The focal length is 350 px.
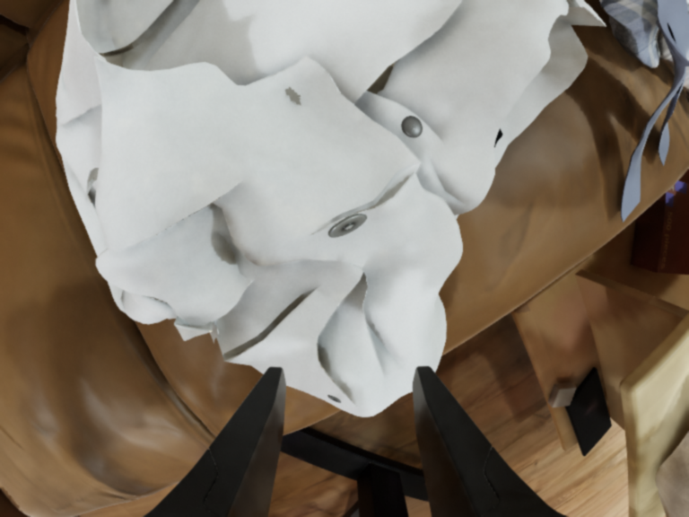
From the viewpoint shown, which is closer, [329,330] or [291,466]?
[329,330]

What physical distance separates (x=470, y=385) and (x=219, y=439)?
0.796m

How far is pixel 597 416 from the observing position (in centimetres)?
62.6

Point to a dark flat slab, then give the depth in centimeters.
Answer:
[588,405], 61.7 centimeters

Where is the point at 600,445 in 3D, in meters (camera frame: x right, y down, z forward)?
(0.850, 0.621, 0.822)

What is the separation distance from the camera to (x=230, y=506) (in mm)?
55

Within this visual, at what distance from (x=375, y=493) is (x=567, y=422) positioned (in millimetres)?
472

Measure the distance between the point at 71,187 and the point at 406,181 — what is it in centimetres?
21.6

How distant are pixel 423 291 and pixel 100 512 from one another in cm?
153.7

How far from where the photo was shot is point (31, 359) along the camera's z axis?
23.3 cm

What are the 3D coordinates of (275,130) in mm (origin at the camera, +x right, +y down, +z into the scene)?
(-24, -45, 116)

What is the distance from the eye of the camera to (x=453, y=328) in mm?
246

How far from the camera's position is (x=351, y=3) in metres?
0.123

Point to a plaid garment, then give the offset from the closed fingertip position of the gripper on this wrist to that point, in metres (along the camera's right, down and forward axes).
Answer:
[641, 20], offset (0.213, -0.208, 0.041)

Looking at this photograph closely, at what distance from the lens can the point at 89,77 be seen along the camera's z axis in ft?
0.299

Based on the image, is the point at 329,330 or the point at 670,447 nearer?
the point at 329,330

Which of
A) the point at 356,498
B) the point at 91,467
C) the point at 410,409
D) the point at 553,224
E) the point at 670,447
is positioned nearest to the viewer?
the point at 553,224

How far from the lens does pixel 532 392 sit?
30.01 inches

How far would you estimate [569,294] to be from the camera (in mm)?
581
